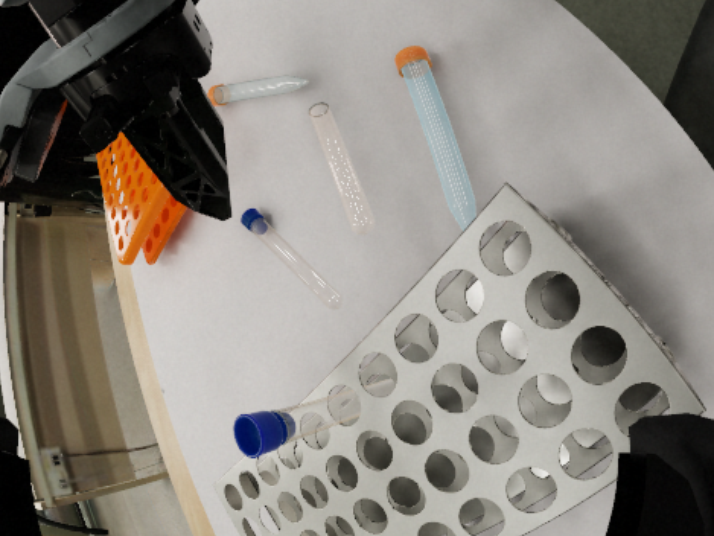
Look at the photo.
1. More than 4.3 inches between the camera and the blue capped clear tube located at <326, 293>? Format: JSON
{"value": true}
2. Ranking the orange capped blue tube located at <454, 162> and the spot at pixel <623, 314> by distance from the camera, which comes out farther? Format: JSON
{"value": "orange capped blue tube located at <454, 162>"}
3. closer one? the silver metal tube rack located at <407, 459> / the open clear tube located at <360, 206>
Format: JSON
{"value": "silver metal tube rack"}
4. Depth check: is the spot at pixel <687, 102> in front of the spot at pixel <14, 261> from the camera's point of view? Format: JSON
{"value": true}
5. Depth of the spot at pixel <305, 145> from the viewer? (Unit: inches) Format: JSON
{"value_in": 11.4}
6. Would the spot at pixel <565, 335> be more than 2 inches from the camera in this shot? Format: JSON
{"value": true}
